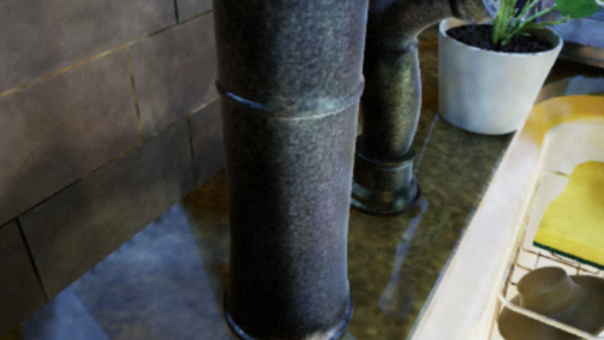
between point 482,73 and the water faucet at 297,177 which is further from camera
Point 482,73.
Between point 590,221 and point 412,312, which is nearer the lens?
Point 412,312.
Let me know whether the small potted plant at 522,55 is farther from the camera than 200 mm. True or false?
True.
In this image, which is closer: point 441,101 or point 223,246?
Point 223,246.
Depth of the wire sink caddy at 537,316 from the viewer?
317 mm.
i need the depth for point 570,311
341 mm.
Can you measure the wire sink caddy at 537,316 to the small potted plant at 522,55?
159 mm.
